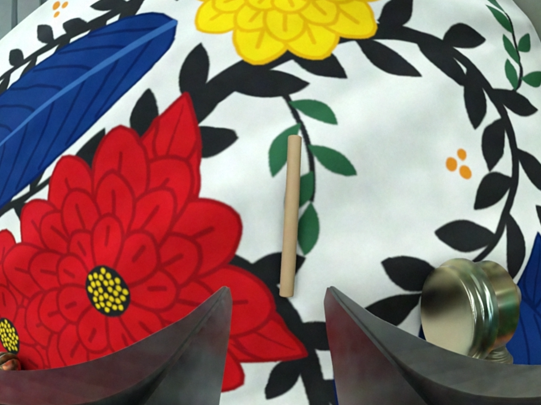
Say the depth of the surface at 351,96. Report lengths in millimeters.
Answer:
175 millimeters.
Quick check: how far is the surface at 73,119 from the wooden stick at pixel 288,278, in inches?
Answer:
7.1 inches.
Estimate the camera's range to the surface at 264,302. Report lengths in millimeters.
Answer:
168 millimeters.
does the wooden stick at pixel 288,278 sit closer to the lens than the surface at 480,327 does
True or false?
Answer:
False.
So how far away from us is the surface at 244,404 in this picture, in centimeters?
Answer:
16.2 centimeters.
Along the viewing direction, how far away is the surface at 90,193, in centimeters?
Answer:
17.9 centimeters.
